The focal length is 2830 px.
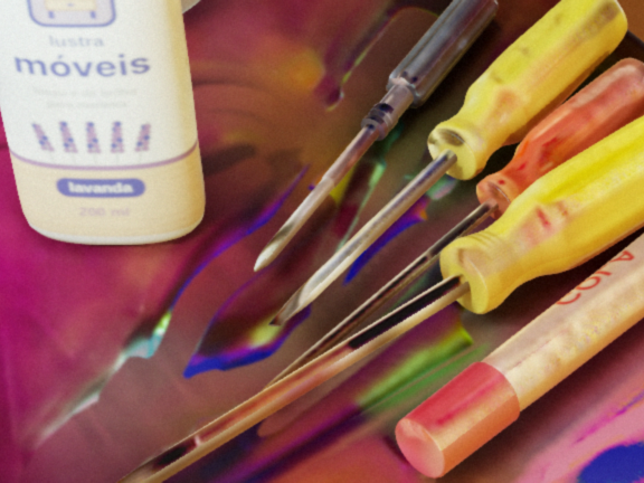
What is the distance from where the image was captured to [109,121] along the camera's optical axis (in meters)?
0.913

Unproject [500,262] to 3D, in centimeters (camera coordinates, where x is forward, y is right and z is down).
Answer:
(90.6, 5.7, 0.7)

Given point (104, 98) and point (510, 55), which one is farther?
point (510, 55)

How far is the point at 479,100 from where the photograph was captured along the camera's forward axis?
0.964 m

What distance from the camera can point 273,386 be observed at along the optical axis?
88.0 centimetres

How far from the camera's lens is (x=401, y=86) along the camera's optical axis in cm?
98.7

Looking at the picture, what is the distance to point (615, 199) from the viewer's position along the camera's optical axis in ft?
3.032

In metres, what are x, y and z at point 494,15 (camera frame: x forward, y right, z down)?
(1.023, 0.063, -0.082)

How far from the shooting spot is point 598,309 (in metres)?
0.899

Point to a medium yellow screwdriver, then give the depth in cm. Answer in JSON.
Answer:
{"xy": [526, 74], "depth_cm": 96.8}

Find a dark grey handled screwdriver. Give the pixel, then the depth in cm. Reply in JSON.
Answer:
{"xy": [447, 28], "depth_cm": 100.3}

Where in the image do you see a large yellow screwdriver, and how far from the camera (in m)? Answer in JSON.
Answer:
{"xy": [611, 197], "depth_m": 0.923}

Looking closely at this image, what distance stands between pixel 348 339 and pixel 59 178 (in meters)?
0.116

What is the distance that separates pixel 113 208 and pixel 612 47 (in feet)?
0.620

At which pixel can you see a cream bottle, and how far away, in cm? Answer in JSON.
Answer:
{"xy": [63, 63], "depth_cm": 89.7}

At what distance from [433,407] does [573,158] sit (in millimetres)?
115

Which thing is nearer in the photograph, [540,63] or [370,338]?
[370,338]

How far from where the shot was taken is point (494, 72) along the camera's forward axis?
97.0cm

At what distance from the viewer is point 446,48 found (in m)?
0.998

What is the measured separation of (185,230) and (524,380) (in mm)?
140
